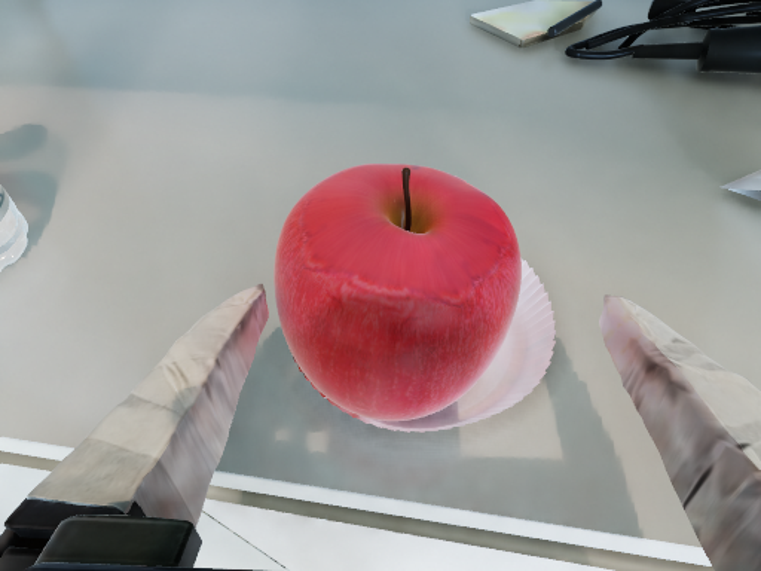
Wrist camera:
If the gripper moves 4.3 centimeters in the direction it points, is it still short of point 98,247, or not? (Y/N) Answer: Y
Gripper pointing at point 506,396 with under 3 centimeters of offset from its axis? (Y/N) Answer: N
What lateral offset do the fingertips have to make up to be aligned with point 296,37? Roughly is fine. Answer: left: 11 centimeters
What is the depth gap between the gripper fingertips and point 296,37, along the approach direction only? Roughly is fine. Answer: about 35 centimeters
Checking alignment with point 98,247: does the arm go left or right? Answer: left
